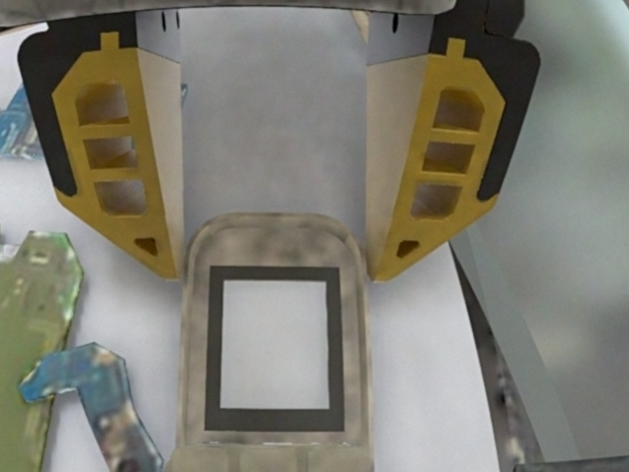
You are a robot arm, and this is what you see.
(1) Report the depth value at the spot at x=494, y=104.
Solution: about 102 mm
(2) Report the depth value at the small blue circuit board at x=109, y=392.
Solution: about 118 mm
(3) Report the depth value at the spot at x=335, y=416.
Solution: about 125 mm
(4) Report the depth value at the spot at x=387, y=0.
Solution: about 36 mm
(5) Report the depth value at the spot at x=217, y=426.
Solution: about 120 mm
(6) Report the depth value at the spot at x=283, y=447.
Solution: about 88 mm
